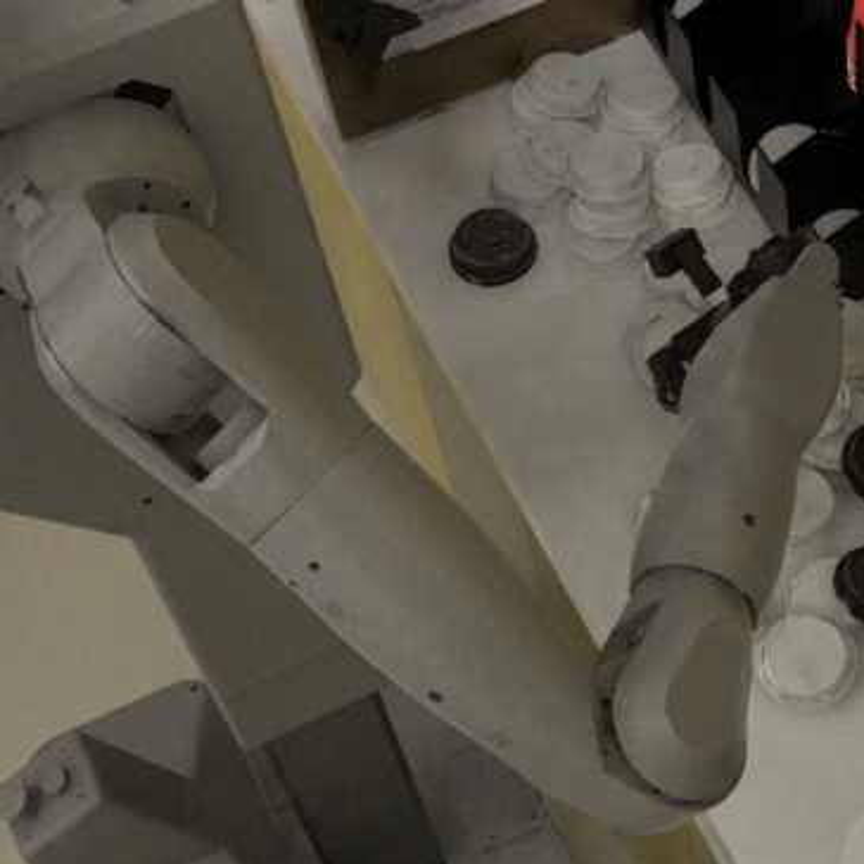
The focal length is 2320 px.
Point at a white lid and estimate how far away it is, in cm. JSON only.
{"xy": [796, 668], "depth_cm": 192.5}
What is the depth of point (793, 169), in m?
2.12
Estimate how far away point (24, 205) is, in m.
1.44
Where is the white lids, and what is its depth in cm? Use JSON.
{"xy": [585, 86], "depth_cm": 226.4}
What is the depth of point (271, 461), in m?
1.42
